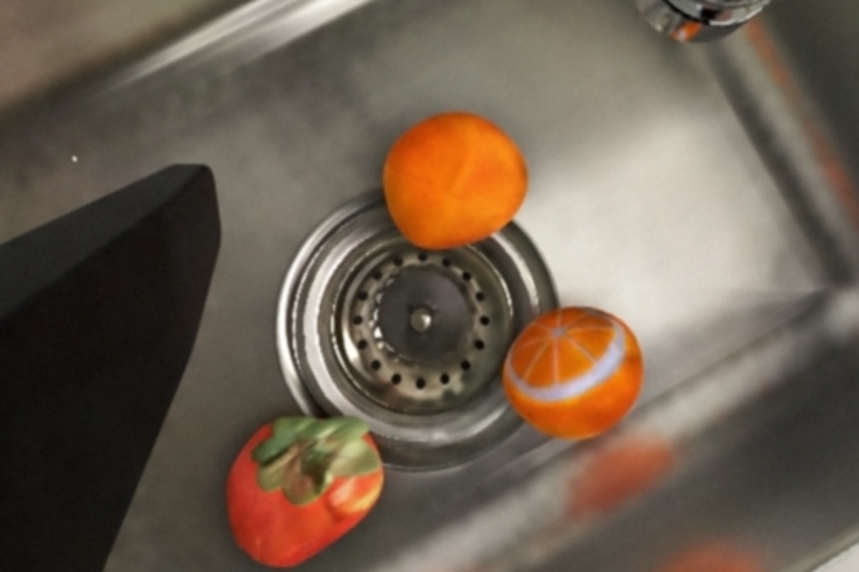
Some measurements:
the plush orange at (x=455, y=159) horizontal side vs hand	left
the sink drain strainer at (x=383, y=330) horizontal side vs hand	left
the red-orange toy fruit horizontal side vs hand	left
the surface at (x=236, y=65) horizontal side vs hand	left
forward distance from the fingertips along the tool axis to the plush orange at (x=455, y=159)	0.225 m
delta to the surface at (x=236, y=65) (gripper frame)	left by 0.125 m / down by 0.096 m / forward by 0.290 m
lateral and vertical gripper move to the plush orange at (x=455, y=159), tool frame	left by 0.028 m / down by 0.109 m
